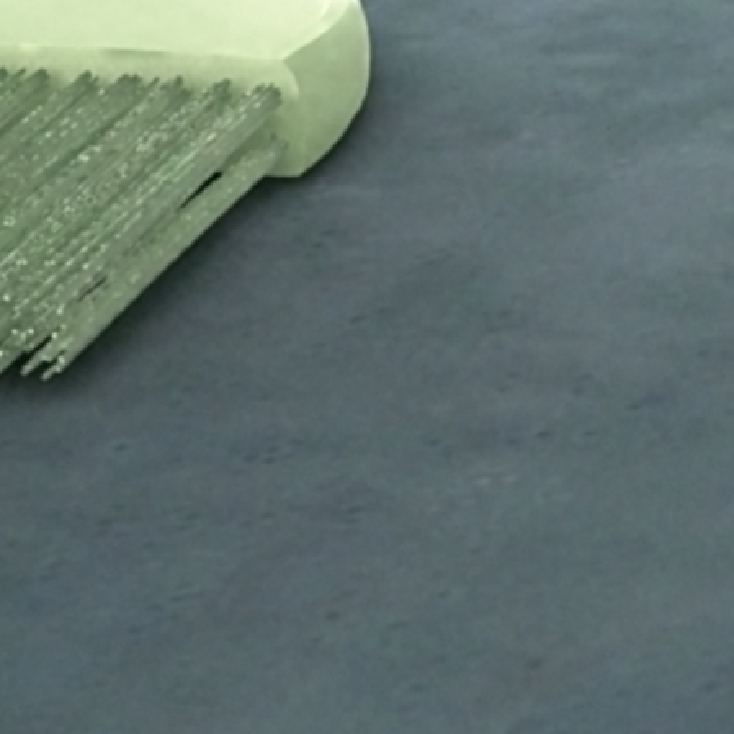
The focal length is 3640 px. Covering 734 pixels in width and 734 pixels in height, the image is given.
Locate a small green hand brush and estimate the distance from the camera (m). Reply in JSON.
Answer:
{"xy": [159, 64], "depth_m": 0.471}

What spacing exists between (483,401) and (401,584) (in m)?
0.041

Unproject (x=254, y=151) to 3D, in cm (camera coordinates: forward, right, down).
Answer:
(46.2, -1.4, -2.7)

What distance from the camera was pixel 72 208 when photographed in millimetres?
439

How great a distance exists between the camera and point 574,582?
36.6 cm

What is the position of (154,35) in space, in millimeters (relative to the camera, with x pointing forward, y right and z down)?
(479, -28, -43)

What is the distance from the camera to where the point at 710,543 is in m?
0.369

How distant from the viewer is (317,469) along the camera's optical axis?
0.396m

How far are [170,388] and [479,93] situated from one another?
0.088m

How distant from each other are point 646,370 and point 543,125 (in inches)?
3.00

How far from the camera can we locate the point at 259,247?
0.452 m

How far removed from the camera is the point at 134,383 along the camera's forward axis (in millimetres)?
422

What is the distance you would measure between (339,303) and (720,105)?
2.69 inches

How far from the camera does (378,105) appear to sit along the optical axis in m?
0.489

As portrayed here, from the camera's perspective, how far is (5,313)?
42.1 cm
